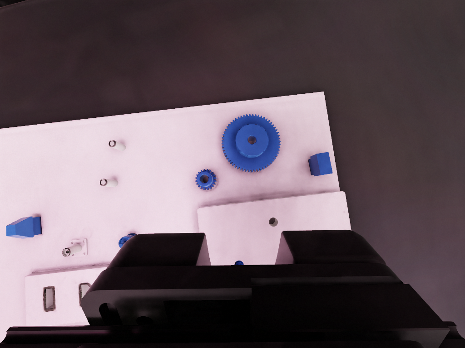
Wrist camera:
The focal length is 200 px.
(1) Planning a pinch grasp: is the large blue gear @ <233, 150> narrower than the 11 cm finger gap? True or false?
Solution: true
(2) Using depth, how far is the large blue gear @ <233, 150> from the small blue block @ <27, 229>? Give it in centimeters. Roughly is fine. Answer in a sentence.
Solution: In the real scene, the large blue gear @ <233, 150> and the small blue block @ <27, 229> are separated by 22 cm, point to point.
